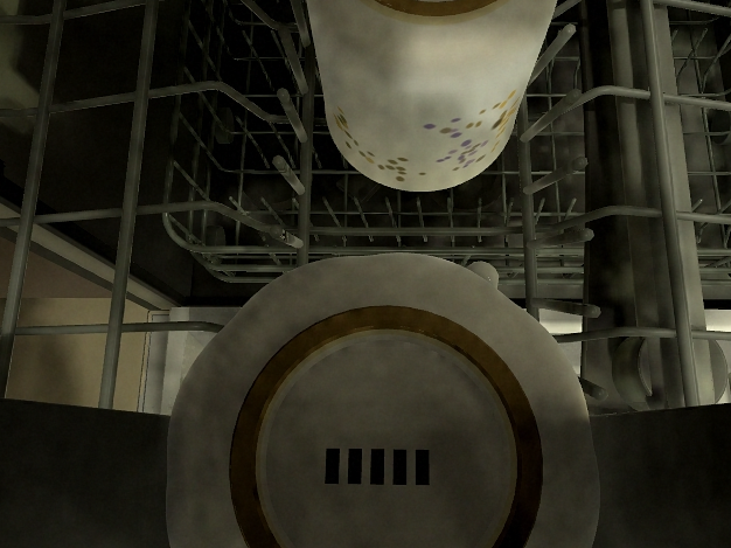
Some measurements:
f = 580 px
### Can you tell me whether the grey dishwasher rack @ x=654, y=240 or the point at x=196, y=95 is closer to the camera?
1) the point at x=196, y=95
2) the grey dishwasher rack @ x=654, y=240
2

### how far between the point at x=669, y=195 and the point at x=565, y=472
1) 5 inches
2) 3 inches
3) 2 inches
1

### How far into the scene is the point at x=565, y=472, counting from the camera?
3 inches

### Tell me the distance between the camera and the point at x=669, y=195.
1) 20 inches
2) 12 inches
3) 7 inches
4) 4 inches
3

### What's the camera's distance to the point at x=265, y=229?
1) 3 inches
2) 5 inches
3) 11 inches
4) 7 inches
4

